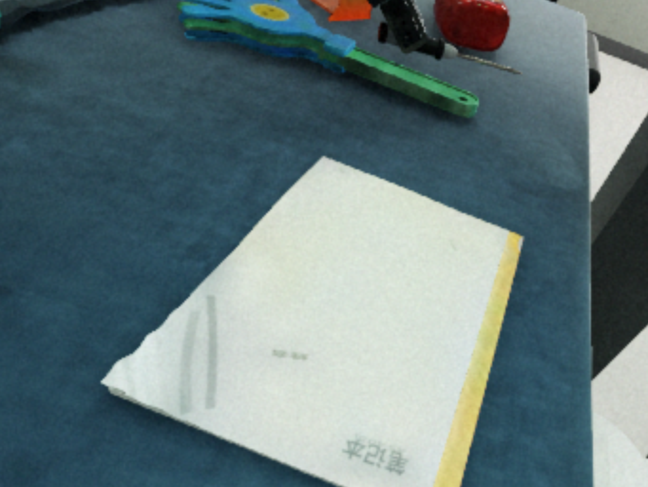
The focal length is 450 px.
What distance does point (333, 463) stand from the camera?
16.3 centimetres

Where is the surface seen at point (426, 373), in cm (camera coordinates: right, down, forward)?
(5.0, 6.6, 20.1)

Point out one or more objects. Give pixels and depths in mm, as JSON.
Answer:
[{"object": "white notepad", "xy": [327, 337], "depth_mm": 214}]

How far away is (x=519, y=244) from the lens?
28.9cm

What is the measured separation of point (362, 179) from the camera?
323mm

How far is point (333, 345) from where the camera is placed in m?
0.211

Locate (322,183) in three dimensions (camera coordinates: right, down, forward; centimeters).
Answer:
(0.4, -2.8, 31.2)

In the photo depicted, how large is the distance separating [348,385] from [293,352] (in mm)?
30

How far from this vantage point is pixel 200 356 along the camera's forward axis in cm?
20.1

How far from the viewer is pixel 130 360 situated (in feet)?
0.637

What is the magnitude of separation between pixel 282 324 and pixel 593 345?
614mm

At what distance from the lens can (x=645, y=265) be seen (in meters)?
0.528

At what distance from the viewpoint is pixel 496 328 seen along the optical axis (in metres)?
0.228

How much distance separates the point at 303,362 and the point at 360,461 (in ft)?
0.178
